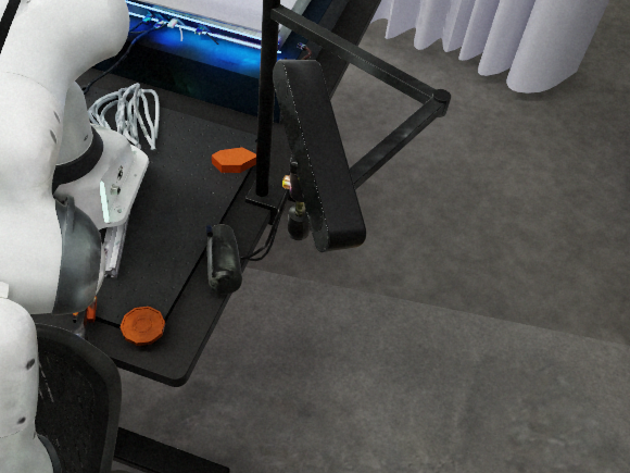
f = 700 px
depth offset the coiled grey cable at [137, 92] relative to the dark grey cylinder at [221, 271] (metres) ... 0.24
pixel [223, 2]/the orange disc at [142, 324] farther from lens ... pixel [223, 2]
pixel [55, 109] vs pixel [331, 355] nearer ... pixel [55, 109]
camera depth of pixel [356, 369] (metres) ... 1.87
pixel [148, 126] distance from viewpoint (metres) ... 1.30
far object pixel [71, 169] vs pixel [356, 333] ... pixel [356, 333]
